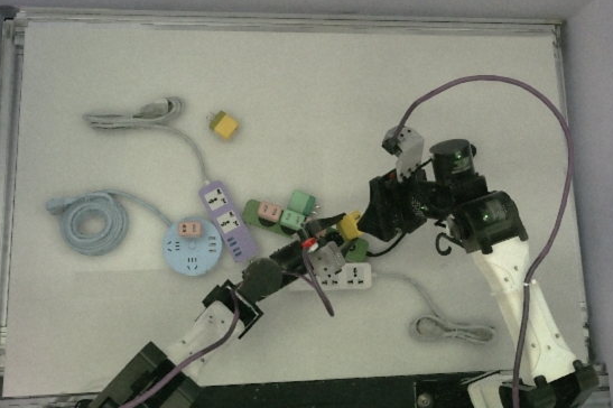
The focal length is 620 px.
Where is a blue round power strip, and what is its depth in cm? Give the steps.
Location: (175, 252)
Edge pixels: (162, 246), (223, 246)
Apparent span = 223 − 162 = 61 px
True span ≈ 11.0 cm
Distance = focal length × true span ÷ apparent span = 620 × 11.0 ÷ 61 = 111.8 cm
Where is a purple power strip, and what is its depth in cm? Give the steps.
Location: (245, 243)
Edge pixels: (205, 180), (248, 258)
Apparent span = √((248 − 205)² + (258 − 180)²) = 89 px
True span ≈ 17.4 cm
Distance = focal length × true span ÷ apparent span = 620 × 17.4 ÷ 89 = 121.2 cm
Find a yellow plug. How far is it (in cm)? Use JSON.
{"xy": [219, 122], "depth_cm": 122.2}
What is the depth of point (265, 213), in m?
1.15
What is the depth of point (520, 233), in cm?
79.8
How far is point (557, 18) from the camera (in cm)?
140.7
